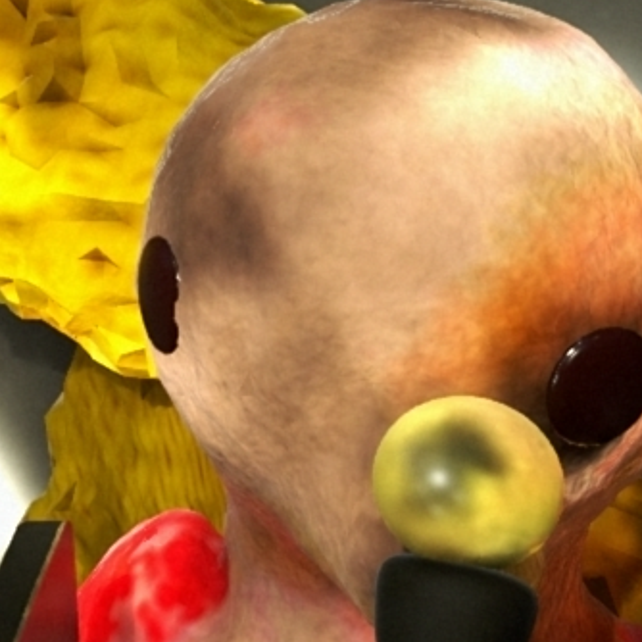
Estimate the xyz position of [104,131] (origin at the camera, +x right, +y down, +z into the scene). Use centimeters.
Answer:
(-3.6, -3.1, 26.0)

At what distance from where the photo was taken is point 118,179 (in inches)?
10.15

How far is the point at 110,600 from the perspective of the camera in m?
0.229

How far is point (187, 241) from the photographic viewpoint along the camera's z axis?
0.185m

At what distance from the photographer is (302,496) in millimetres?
184

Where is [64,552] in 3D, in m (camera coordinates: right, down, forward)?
(-0.033, 0.029, 0.202)

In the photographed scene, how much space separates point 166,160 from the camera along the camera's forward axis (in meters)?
0.202

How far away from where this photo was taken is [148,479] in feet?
0.934

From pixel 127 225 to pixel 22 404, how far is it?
0.255ft

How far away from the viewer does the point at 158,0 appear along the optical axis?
0.862 ft

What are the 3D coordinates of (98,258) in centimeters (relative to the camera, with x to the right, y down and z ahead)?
(-3.7, -1.0, 26.0)

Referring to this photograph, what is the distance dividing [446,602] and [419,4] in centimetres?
7.7

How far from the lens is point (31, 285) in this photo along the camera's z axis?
268mm

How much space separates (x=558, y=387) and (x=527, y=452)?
15 mm

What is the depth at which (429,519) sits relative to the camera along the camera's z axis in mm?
157
